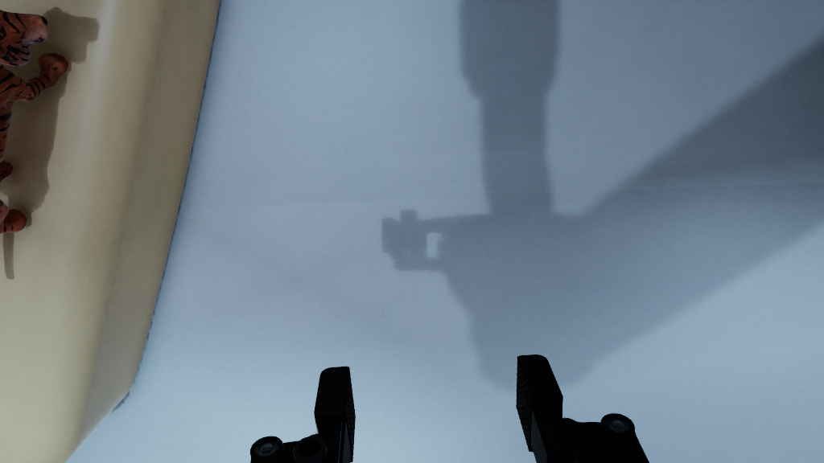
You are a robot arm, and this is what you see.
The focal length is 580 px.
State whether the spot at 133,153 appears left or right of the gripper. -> Left.
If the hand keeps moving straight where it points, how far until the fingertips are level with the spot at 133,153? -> 13.5 centimetres.
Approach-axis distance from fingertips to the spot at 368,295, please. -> 19.1 centimetres.
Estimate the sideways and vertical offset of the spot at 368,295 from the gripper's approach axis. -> 2.7 centimetres to the left, 8.1 centimetres down.
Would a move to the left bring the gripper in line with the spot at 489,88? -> No.
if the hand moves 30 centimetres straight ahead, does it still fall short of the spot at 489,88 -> No.
